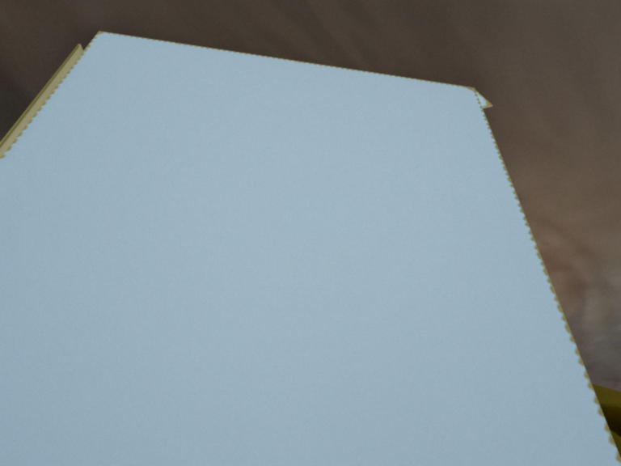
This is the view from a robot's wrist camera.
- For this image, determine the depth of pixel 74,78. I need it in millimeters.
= 85
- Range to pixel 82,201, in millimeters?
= 65
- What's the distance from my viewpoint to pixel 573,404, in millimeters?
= 53
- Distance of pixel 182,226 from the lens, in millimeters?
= 64
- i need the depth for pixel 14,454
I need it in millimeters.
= 42
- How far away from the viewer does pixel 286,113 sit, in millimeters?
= 86
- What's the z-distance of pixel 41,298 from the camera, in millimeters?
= 53
